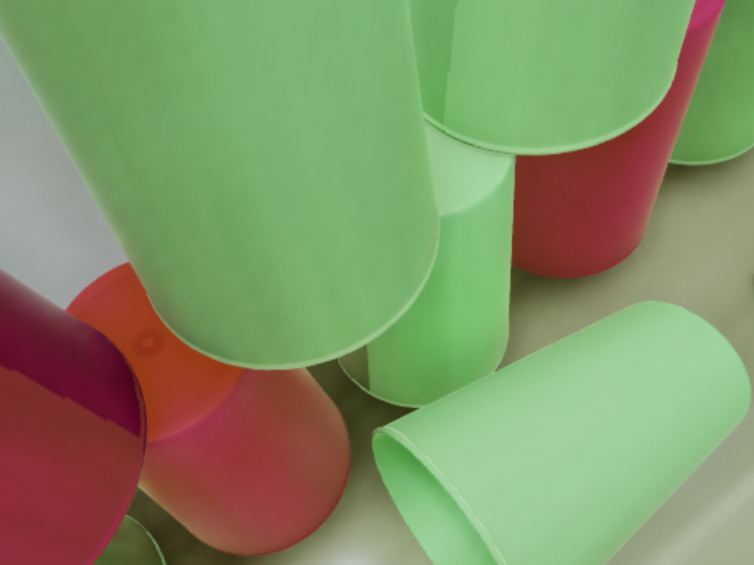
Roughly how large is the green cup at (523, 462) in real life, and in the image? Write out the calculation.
Real span ≈ 9.6 cm
Endpoints: (431, 560), (672, 304)
Apparent span = √((672 - 431)² + (560 - 304)²) = 352 px
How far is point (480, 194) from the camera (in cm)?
11.7
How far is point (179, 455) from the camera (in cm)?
10.8
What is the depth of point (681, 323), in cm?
14.5
